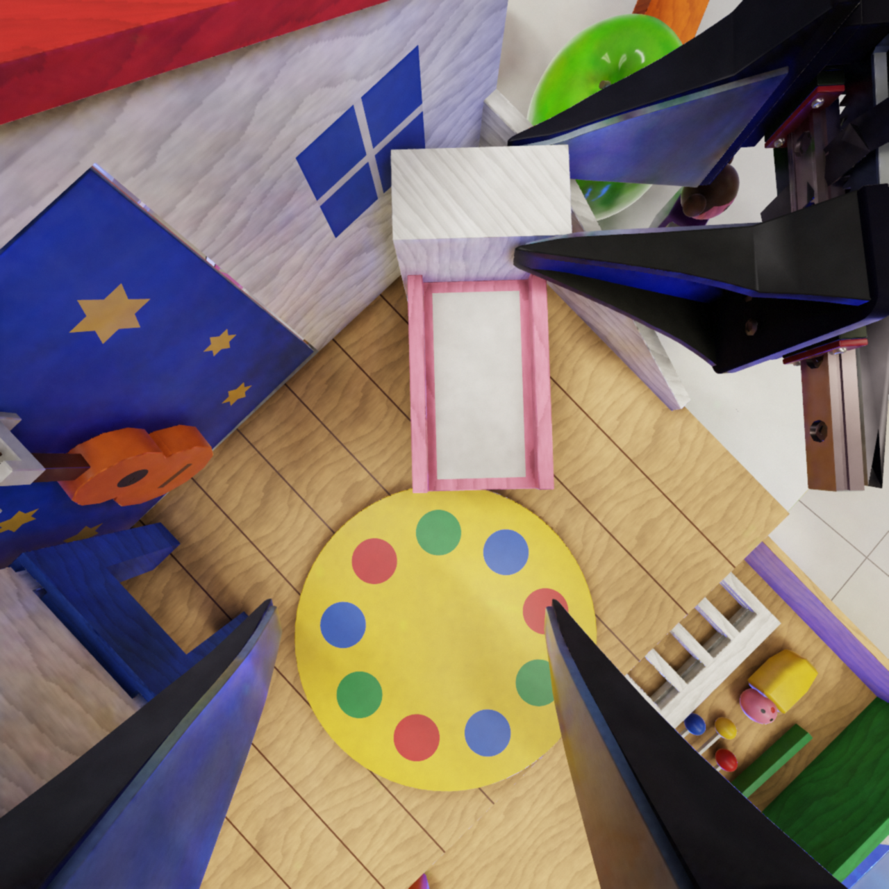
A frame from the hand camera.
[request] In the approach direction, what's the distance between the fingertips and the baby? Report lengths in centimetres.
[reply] 6 centimeters
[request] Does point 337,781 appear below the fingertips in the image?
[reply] yes
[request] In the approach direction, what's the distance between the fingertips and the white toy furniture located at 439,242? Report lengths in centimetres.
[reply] 6 centimeters
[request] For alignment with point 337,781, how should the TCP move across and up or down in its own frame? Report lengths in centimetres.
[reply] left 4 centimeters, down 13 centimeters
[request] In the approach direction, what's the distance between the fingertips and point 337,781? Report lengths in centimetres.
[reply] 3 centimeters
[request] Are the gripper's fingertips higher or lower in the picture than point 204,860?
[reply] higher
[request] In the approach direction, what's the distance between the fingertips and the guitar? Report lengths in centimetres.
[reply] 3 centimeters
